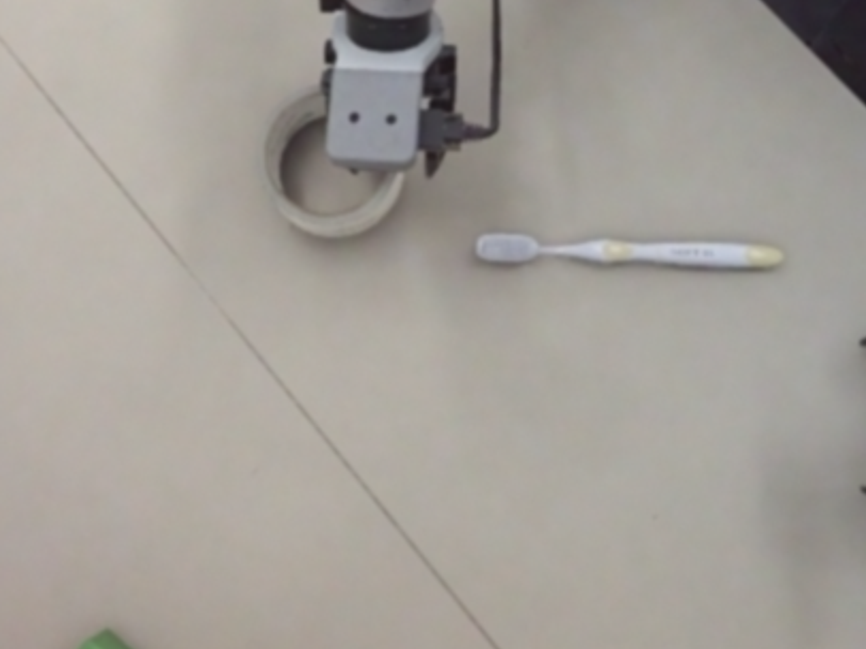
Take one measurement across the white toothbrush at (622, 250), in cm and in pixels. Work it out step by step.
True span ≈ 18.8 cm
Endpoints: (478, 246), (782, 255)
Apparent span = √((782 - 478)² + (255 - 246)²) = 304 px
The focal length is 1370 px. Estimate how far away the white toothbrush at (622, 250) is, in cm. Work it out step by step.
Depth = focal length × true span / apparent span = 1370 × 18.8 / 304 = 84.7 cm
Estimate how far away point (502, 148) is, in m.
0.890
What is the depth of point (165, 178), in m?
0.914
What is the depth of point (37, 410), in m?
0.898
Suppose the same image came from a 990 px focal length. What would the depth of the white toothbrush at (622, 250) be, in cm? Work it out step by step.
Depth = focal length × true span / apparent span = 990 × 18.8 / 304 = 61.2 cm
